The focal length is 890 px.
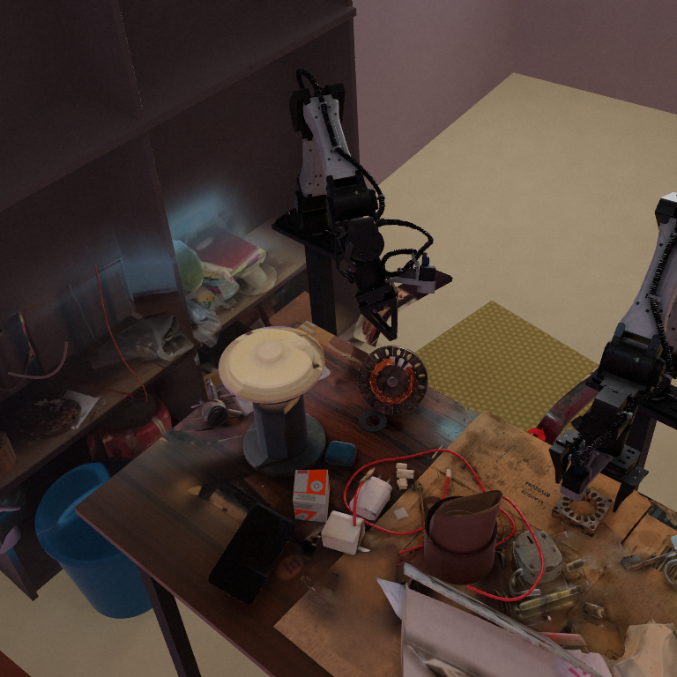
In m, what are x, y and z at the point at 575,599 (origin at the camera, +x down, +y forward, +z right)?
(0.393, 1.334, 0.356)

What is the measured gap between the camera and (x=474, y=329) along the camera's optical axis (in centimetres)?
221.4

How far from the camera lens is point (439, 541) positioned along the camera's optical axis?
133.2cm

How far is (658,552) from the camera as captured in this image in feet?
4.547

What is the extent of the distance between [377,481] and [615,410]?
0.430 meters

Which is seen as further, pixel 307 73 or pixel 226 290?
pixel 226 290

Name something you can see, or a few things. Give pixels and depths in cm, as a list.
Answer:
- black phone (253, 553): 137.5 cm
- dark grey round armature (396, 386): 161.0 cm
- dark blue grey spool (293, 441): 152.9 cm
- cream round disc (241, 368): 144.4 cm
- brown sandpaper roll (453, 543): 132.0 cm

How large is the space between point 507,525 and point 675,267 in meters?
0.484

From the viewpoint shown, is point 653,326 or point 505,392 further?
point 505,392

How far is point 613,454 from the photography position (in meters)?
1.354

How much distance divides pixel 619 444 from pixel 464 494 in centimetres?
27.6

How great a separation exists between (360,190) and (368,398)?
37.6 cm

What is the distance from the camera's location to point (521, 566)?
1.355 meters

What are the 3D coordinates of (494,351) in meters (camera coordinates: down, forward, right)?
(0.031, 2.152, 0.377)

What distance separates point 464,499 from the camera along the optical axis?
1363 mm

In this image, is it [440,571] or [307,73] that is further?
[307,73]

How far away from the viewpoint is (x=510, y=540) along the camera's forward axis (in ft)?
4.647

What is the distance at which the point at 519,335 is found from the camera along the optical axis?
7.179 feet
